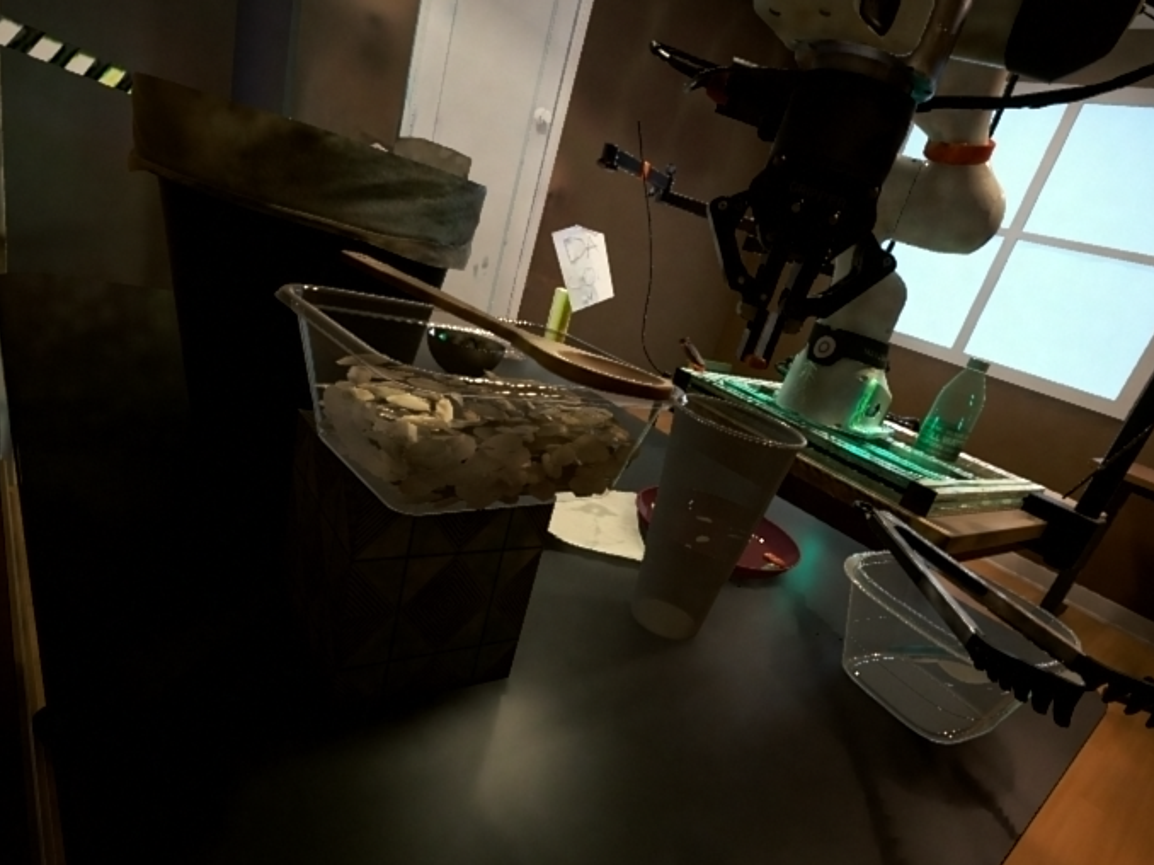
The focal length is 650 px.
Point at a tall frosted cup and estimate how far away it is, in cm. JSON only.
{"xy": [737, 477], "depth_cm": 43.2}
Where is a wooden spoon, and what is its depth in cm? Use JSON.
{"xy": [618, 382], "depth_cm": 26.8}
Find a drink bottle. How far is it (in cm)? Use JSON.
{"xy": [959, 414], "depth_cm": 94.3}
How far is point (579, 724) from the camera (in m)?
0.388
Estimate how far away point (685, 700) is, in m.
0.438
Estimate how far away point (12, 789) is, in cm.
94.7
